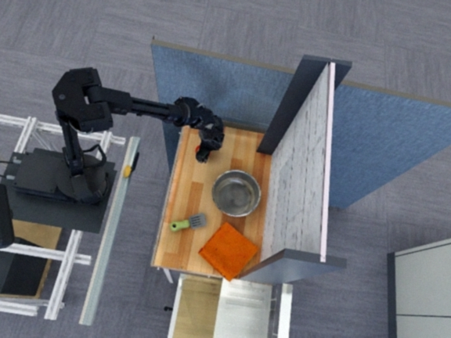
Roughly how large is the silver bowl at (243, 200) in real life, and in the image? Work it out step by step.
Real size ≈ 12.0 cm
Opposite edges: (212, 193), (260, 193)
Apparent size = 260 - 212 = 48 px
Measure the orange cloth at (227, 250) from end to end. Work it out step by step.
Real size ≈ 10.6 cm
Opposite edges: (211, 237), (245, 265)
Apparent size = sqrt((245 - 211)^2 + (265 - 237)^2) = 44 px
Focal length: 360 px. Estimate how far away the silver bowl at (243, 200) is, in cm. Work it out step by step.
Depth = focal length * real size / apparent size = 360 * 12.0 / 48 = 90.0 cm
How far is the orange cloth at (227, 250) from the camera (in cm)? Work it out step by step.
Depth = focal length * real size / apparent size = 360 * 10.6 / 44 = 86.7 cm
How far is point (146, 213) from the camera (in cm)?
147.9
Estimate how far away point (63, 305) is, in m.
1.255
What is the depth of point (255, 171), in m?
0.960
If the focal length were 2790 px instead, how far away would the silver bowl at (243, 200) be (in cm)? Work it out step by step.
Depth = focal length * real size / apparent size = 2790 * 12.0 / 48 = 697.5 cm
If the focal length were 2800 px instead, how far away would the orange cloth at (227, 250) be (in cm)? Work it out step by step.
Depth = focal length * real size / apparent size = 2800 * 10.6 / 44 = 674.5 cm
